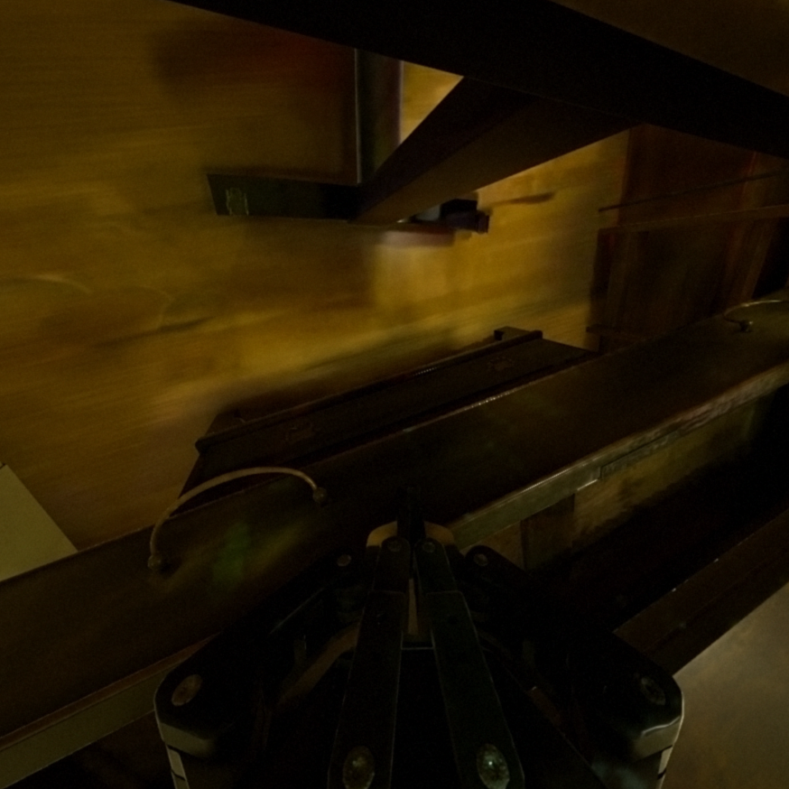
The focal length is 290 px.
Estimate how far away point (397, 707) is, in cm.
6.7
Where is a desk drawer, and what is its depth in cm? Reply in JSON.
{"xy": [507, 370], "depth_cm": 74.8}
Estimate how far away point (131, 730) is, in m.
0.225
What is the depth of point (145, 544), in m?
0.181
